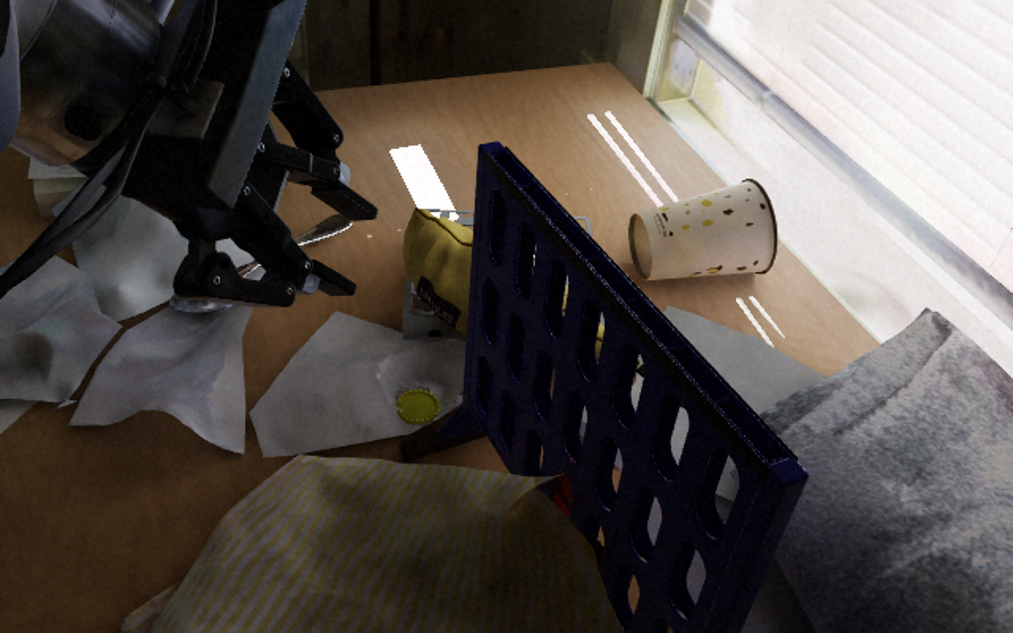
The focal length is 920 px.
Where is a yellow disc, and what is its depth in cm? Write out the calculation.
Pixel: (417, 409)
Endpoints: (398, 407), (439, 407)
Size in the image = 439 − 398 = 41 px
Real size ≈ 3.0 cm
Depth = focal length × real size ÷ size in the image = 920 × 3.0 ÷ 41 = 67.3 cm
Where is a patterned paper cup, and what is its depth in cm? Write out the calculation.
Pixel: (663, 239)
Endpoints: (628, 233), (777, 225)
Size in the image = √((777 − 628)² + (233 − 225)²) = 149 px
Real size ≈ 12.9 cm
Depth = focal length × real size ÷ size in the image = 920 × 12.9 ÷ 149 = 79.7 cm
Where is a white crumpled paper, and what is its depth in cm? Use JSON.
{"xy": [160, 371], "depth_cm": 65.8}
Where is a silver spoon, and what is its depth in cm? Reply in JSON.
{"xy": [317, 233], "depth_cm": 81.2}
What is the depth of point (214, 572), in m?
0.521
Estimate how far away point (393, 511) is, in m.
0.564
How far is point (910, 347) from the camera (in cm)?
64.4
